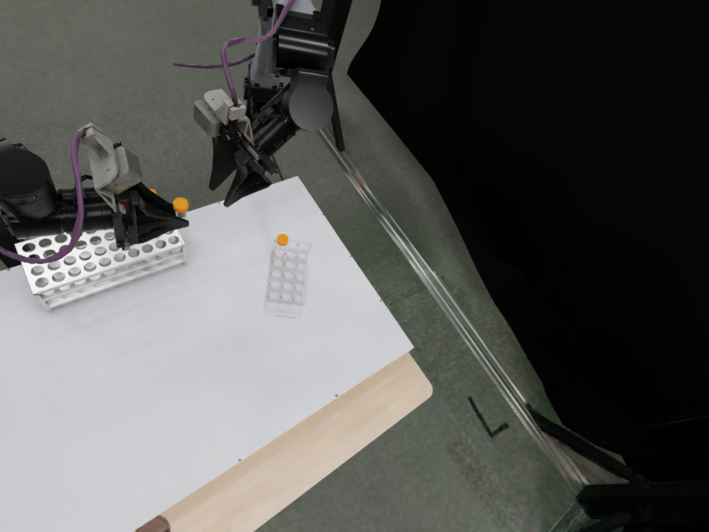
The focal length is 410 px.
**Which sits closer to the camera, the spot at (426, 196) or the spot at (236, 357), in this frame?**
The spot at (236, 357)

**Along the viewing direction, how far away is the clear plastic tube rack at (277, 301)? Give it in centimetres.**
77 centimeters

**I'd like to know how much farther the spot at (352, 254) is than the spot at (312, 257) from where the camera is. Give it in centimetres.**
86 centimeters

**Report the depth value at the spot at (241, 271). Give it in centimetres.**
86 centimeters

